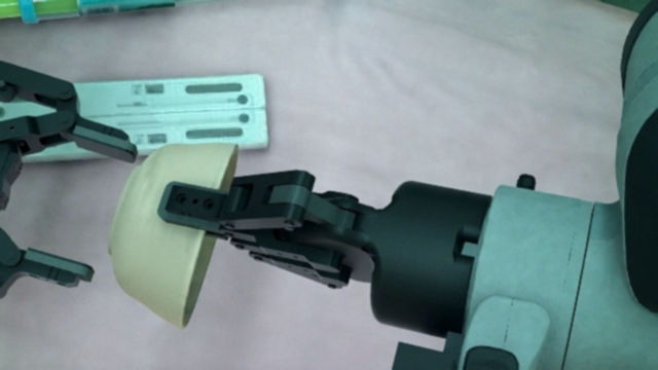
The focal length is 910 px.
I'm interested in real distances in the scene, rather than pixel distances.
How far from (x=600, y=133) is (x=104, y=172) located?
42.1 cm

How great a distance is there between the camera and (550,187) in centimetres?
77.0

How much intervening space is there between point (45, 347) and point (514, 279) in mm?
407

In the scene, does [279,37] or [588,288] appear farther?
[279,37]

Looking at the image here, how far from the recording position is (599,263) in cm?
40.4

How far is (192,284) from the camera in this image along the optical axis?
1.933ft

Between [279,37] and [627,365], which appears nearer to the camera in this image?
[627,365]

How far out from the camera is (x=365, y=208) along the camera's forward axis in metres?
0.440

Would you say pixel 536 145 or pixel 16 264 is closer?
pixel 16 264

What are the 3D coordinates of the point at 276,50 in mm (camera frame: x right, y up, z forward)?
(-45, 114, 776)

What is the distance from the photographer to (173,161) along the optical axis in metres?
0.516

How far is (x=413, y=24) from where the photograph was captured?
79.9 cm

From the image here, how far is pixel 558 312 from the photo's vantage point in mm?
405

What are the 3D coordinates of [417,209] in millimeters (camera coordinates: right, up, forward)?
(43, -12, 438)

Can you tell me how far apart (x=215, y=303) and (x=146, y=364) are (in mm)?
68

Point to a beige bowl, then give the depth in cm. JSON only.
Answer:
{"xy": [167, 284], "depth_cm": 50.1}

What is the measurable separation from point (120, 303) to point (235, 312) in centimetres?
8.8

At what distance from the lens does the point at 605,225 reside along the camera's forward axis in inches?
16.33
